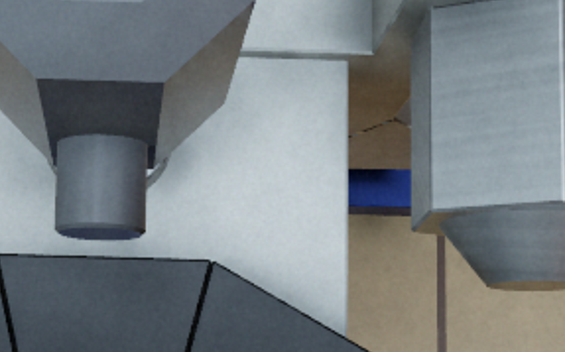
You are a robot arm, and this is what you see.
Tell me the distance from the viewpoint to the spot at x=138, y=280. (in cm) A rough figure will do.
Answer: 15 centimetres
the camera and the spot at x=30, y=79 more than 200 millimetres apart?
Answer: no
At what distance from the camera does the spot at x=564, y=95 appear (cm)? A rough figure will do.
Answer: 13 centimetres
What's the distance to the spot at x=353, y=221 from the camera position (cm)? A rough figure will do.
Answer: 27 centimetres
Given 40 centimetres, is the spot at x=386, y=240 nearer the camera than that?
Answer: yes
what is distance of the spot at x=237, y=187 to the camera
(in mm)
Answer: 157 millimetres
